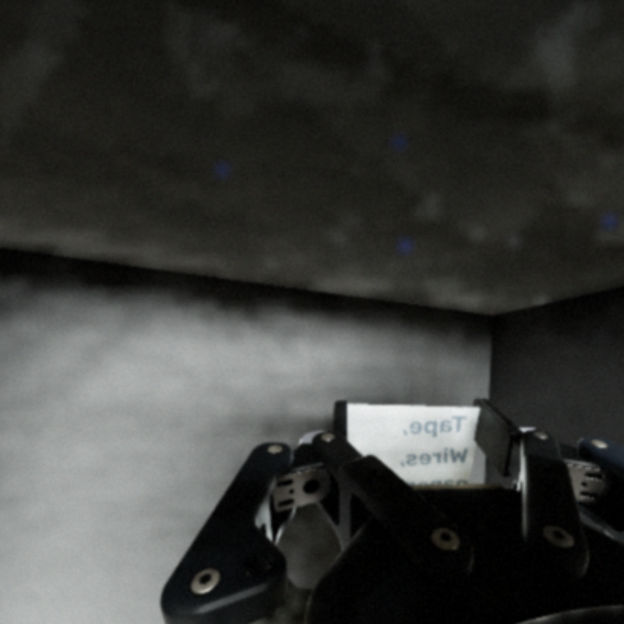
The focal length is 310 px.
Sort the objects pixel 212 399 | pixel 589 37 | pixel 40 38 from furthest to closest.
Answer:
pixel 212 399
pixel 40 38
pixel 589 37

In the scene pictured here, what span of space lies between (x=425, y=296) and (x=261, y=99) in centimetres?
15.6

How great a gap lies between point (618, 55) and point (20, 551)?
0.939ft

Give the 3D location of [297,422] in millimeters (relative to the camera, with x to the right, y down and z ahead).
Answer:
(-7, 77, 196)

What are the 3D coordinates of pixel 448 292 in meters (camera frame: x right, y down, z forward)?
(0.088, -0.008, 0.185)

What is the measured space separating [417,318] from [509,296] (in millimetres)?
63

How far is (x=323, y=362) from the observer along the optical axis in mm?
206

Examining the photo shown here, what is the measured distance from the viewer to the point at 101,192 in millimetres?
121

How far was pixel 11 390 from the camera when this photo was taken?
183 millimetres

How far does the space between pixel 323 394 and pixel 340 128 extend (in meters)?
0.160

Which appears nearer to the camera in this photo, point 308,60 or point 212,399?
point 308,60

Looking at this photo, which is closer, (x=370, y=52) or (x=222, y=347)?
(x=370, y=52)

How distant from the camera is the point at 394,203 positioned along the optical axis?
0.100 m

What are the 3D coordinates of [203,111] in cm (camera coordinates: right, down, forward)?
(-2.1, -3.9, 7.8)

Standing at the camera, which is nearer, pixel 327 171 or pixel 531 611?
pixel 531 611

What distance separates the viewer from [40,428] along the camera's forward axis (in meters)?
0.181

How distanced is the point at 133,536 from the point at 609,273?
28.4 centimetres

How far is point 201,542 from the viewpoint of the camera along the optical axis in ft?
0.218

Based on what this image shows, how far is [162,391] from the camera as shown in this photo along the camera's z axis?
19.1cm

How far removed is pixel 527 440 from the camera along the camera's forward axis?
9.5 cm

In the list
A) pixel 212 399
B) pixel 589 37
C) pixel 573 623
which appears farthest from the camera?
pixel 212 399

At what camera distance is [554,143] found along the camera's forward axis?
67 millimetres

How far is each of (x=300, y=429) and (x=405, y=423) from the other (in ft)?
0.261
